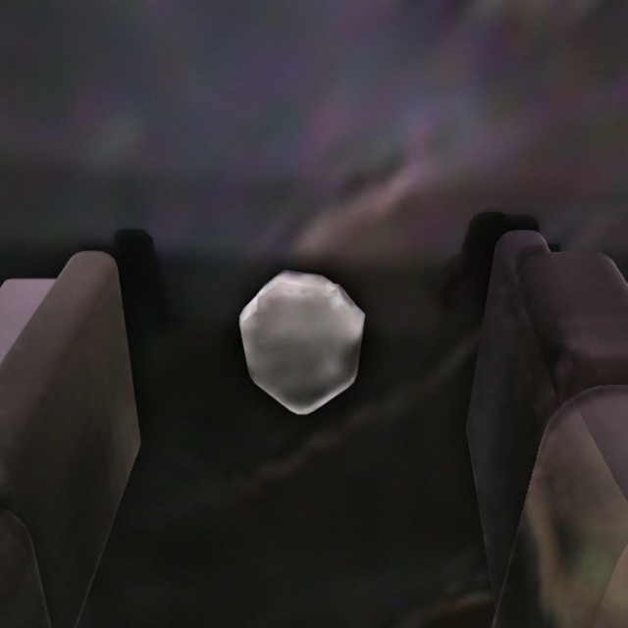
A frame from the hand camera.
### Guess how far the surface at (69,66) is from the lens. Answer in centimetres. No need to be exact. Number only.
7

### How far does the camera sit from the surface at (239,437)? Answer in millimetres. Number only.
97

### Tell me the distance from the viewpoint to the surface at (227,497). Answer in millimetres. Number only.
103

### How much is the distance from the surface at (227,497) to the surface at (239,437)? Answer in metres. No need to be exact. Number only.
0.01

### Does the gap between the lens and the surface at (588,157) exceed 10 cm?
No

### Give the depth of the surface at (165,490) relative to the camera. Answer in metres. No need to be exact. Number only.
0.10

